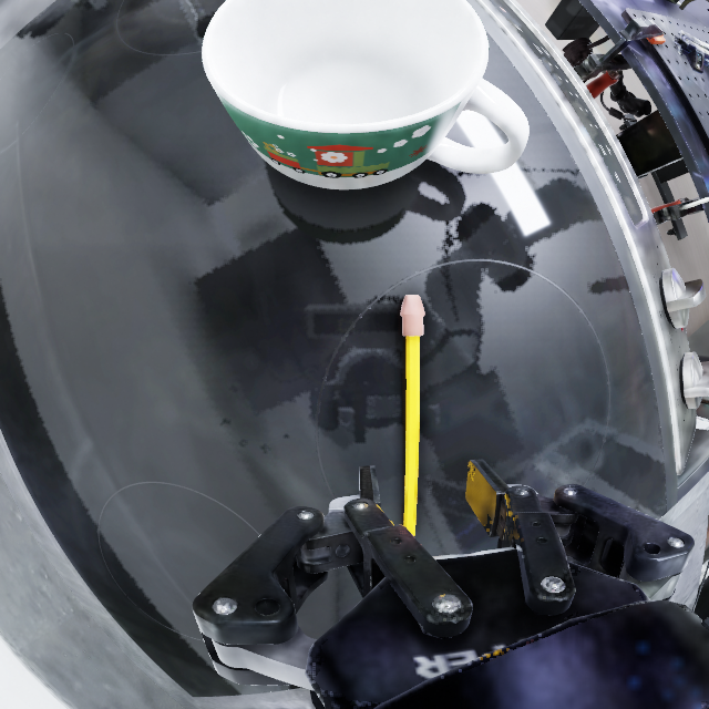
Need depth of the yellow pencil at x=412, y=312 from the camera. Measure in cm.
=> Estimated at 19 centimetres.
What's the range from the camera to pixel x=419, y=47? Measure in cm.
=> Its depth is about 15 centimetres.
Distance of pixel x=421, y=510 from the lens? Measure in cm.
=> Maybe 21 centimetres.
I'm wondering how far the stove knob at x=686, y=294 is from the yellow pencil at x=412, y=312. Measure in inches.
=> About 9 inches apart.
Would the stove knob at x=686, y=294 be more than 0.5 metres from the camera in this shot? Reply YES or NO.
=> NO
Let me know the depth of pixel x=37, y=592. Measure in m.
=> Estimated at 0.18 metres.
